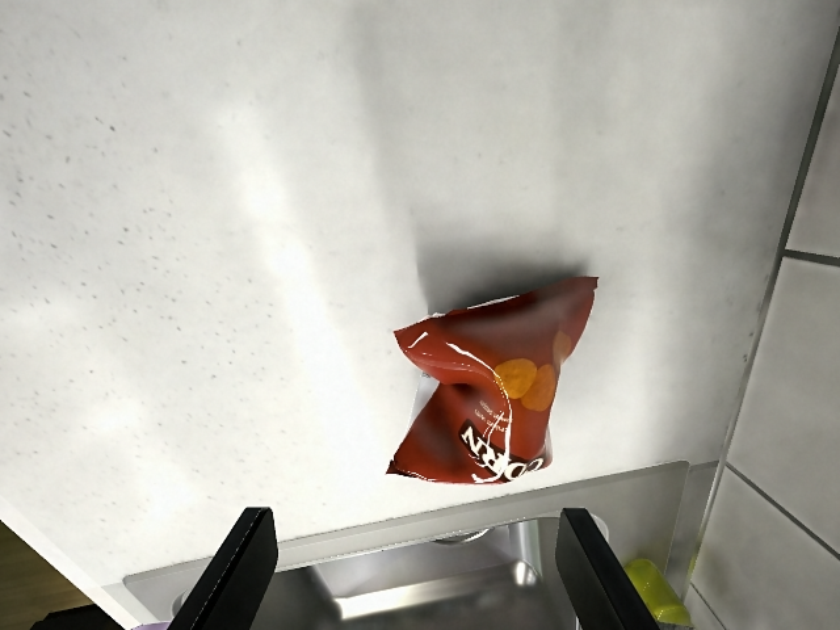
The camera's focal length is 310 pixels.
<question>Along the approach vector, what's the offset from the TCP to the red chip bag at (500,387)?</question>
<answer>62 millimeters</answer>
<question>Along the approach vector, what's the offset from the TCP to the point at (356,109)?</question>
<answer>98 millimeters</answer>
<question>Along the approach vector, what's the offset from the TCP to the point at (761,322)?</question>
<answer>137 millimeters</answer>
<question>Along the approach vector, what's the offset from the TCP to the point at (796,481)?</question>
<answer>107 millimeters</answer>
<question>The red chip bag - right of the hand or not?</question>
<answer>Yes</answer>
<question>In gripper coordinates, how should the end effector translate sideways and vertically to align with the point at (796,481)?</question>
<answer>Right by 285 millimeters / down by 92 millimeters</answer>
